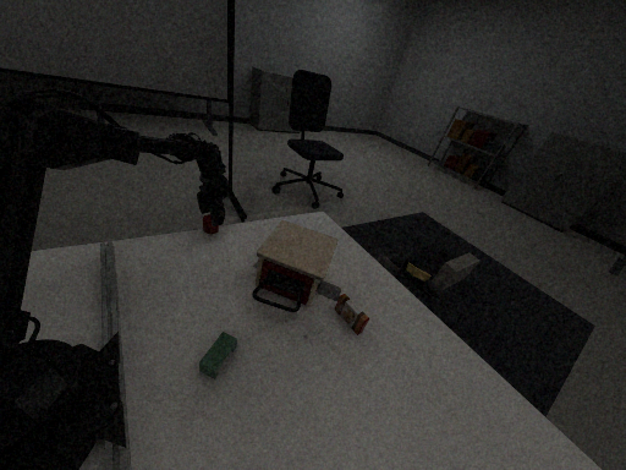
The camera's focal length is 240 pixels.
Find the distance between the black drawer handle at (289, 283) and the camera. (in cm) Looks like 50.9 cm.
The wooden drawer box at (290, 245) is further than the green block at (212, 356) by how much (cm)? 14.9 cm more distance.
Could you estimate how far the spot at pixel (285, 333) is from the camera (cm)? Maybe 47.1 cm.
Is it the case that the spot at pixel (468, 466) lies farther from the camera than the spot at pixel (53, 37)? No
From the camera, how far is the spot at pixel (122, 5) (cm)? 121.1 cm, roughly.
Which would the camera see as farther away: the spot at pixel (230, 146) or the spot at pixel (399, 371)? The spot at pixel (230, 146) sits farther back.
what depth is the spot at pixel (206, 291) at
(in cm) I'd estimate 50.9 cm.
